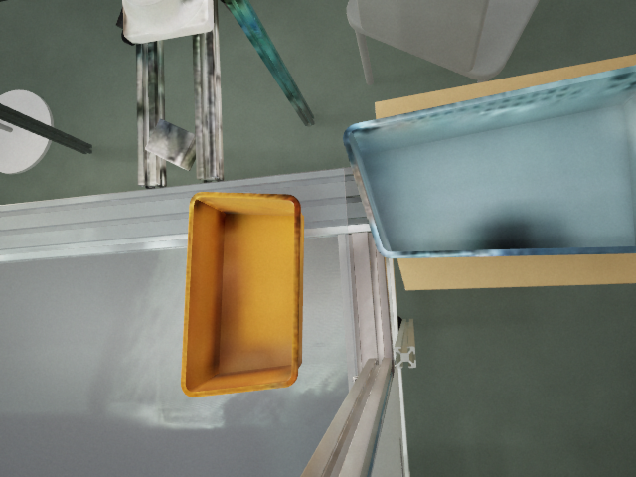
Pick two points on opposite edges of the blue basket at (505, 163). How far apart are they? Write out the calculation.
True span ≈ 16.7 cm
Endpoints: (489, 95), (492, 256)
Span in pixels = √((492 - 489)² + (256 - 95)²) = 161 px
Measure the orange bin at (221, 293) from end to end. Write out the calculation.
True span ≈ 23.6 cm
Endpoints: (240, 392), (246, 192)
Span in pixels = √((246 - 240)² + (392 - 192)²) = 200 px
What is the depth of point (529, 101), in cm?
50.1
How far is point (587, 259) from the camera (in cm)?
53.2
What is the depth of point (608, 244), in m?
0.527
